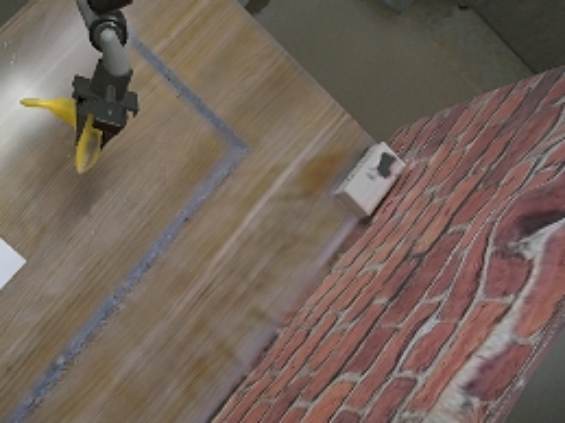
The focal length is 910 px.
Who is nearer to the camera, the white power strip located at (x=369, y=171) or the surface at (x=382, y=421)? the surface at (x=382, y=421)
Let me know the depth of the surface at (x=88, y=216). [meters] about 1.58 metres
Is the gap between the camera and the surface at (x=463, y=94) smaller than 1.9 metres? no
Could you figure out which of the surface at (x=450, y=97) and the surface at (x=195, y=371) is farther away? the surface at (x=450, y=97)
